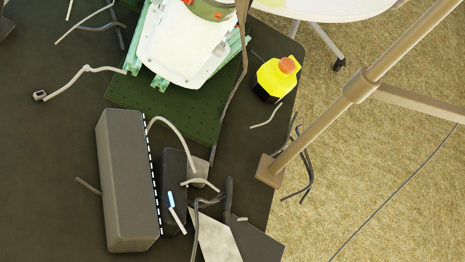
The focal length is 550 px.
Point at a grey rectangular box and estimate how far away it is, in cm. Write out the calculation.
Pixel: (113, 128)
Endpoints: (119, 109), (134, 251)
Apparent size = sqrt((134 - 119)^2 + (251 - 109)^2) = 143 px
Physical size ≈ 23.9 cm
Depth = focal length * physical size / apparent size = 550 * 23.9 / 143 = 91.9 cm
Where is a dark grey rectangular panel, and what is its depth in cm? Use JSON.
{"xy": [252, 241], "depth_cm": 95.0}
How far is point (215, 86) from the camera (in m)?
1.133
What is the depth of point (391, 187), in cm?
235.2
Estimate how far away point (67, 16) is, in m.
1.033
